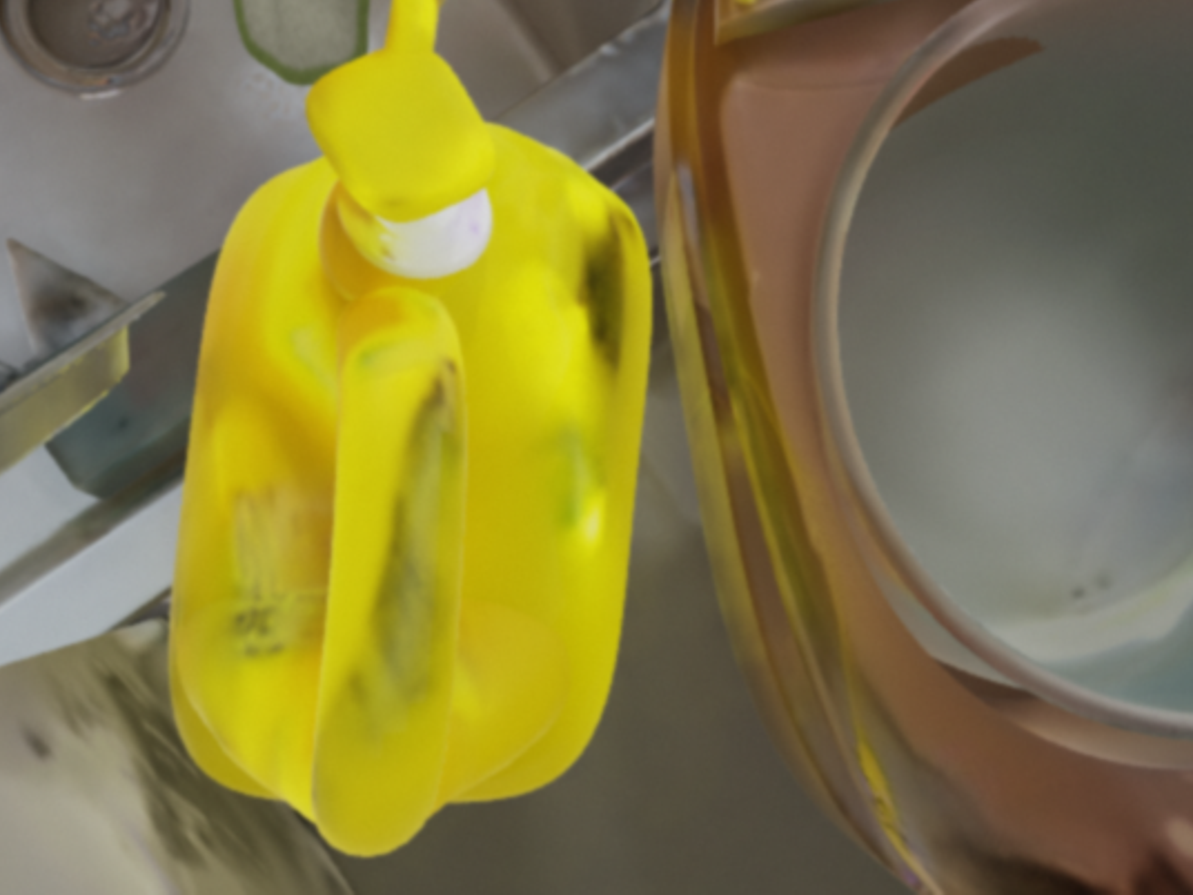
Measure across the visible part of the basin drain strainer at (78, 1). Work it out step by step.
Real span ≈ 8.7 cm
Endpoints: (17, 1), (164, 1)
Apparent span = 164 - 17 = 147 px
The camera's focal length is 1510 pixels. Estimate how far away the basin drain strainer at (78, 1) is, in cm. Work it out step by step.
Distance = focal length × real span / apparent span = 1510 × 8.7 / 147 = 89.4 cm
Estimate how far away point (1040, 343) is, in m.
0.584
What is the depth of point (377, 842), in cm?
31.0
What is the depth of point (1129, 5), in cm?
47.7
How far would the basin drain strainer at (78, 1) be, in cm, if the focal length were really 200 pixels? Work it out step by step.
Distance = focal length × real span / apparent span = 200 × 8.7 / 147 = 11.8 cm
